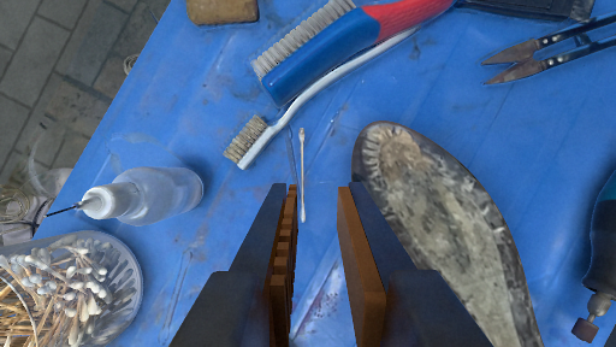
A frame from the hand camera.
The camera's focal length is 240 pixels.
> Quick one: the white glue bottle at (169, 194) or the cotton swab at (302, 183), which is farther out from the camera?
cotton swab
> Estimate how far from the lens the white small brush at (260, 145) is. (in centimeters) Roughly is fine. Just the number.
18
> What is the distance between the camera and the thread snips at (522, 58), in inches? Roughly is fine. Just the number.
7
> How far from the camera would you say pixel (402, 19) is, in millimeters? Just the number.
165
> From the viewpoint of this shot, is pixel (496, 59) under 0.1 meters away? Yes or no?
no
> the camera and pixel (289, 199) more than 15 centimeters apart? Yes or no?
no
